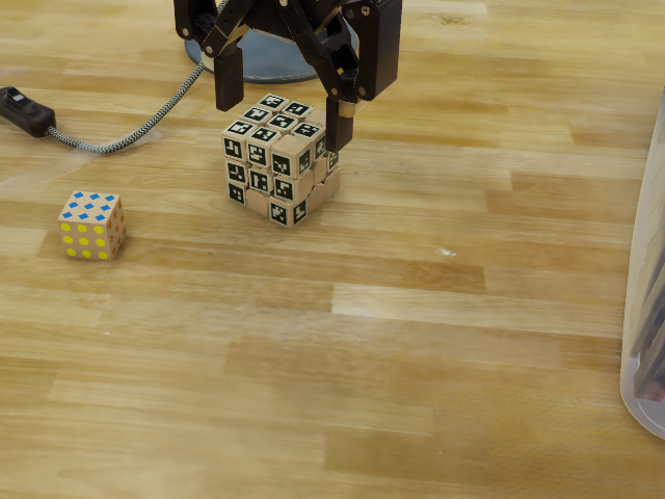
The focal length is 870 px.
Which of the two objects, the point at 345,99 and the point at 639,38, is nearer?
the point at 345,99

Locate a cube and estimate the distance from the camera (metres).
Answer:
[283, 186], 0.547 metres

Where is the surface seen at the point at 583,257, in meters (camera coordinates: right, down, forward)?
(0.157, 0.005, 0.547)

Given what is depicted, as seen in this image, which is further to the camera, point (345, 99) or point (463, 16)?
point (463, 16)

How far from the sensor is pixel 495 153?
0.636 meters

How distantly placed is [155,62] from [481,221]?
12.64 inches

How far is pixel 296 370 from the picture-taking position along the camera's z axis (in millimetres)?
468

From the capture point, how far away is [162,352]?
0.475 metres

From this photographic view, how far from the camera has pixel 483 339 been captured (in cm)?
49.0

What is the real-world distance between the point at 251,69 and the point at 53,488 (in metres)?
0.403

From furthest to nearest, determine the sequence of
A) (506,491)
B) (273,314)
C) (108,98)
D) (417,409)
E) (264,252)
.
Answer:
(108,98), (264,252), (273,314), (417,409), (506,491)

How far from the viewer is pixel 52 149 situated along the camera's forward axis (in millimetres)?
624

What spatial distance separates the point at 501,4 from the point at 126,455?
1.940ft

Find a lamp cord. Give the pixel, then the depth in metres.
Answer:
(156,117), 0.631 metres

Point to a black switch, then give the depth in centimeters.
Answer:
(42, 115), 62.6 centimeters

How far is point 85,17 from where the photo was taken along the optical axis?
79.0 cm

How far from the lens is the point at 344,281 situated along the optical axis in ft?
1.720

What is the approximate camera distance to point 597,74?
0.733 meters

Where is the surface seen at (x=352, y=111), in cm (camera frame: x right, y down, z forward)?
(1.2, -8.0, 50.9)

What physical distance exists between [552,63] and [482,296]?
31.0cm
